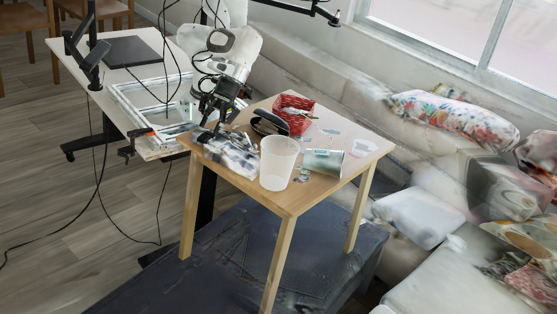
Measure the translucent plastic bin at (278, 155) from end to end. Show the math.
Physical size: about 16.5 cm
Endpoints: (264, 188), (283, 135)
Size in pixels = sqrt((283 - 264)^2 + (188 - 135)^2) = 56 px
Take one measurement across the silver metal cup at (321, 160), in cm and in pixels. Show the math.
Physical size: about 12.7 cm
Endpoints: (303, 157), (343, 164)
Size in pixels = sqrt((343 - 303)^2 + (164 - 157)^2) = 41 px
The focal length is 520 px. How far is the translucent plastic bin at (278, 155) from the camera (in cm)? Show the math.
Depth = focal length * physical size / size in pixels = 520 * 16.5 / 56 = 153.2 cm
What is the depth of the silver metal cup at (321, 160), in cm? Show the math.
Depth = focal length * physical size / size in pixels = 520 * 12.7 / 41 = 161.1 cm
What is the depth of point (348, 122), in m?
1.956
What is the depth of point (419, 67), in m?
3.121
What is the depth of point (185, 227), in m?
1.902
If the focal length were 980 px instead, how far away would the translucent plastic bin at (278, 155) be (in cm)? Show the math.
Depth = focal length * physical size / size in pixels = 980 * 16.5 / 56 = 288.8 cm
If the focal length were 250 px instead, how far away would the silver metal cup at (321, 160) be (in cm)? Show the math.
Depth = focal length * physical size / size in pixels = 250 * 12.7 / 41 = 77.4 cm
